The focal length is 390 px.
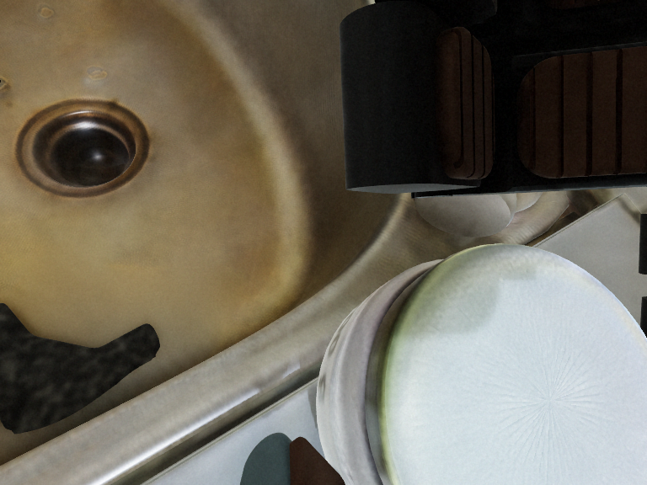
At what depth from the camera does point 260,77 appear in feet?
1.343

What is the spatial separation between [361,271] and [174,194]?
0.267 meters

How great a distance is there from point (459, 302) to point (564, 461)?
37mm

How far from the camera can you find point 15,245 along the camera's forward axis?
0.328m

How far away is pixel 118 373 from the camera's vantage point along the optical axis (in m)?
0.295

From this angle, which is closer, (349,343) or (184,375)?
(349,343)

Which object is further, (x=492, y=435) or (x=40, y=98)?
(x=40, y=98)

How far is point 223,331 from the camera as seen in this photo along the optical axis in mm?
321

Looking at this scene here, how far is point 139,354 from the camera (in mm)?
304

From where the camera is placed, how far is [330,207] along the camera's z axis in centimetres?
32.6

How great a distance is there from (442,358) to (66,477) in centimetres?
11.4

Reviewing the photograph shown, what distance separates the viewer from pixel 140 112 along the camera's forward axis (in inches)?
15.92

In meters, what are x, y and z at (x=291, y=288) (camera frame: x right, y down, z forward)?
(-0.028, 0.040, 0.339)

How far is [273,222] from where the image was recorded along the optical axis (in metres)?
0.372

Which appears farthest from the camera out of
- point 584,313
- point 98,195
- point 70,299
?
point 98,195

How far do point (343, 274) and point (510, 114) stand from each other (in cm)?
11.4

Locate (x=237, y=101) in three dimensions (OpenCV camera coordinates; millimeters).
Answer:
(-91, -149, 416)

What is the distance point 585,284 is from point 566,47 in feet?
0.187

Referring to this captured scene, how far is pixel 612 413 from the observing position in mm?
85

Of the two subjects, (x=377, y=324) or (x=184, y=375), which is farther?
(x=184, y=375)

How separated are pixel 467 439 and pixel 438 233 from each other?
12.1cm

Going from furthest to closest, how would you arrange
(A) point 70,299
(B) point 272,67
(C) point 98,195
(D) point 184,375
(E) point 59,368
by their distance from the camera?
(B) point 272,67 > (C) point 98,195 > (A) point 70,299 > (E) point 59,368 > (D) point 184,375

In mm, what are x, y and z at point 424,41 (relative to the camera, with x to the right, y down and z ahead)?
(11, -22, 43)
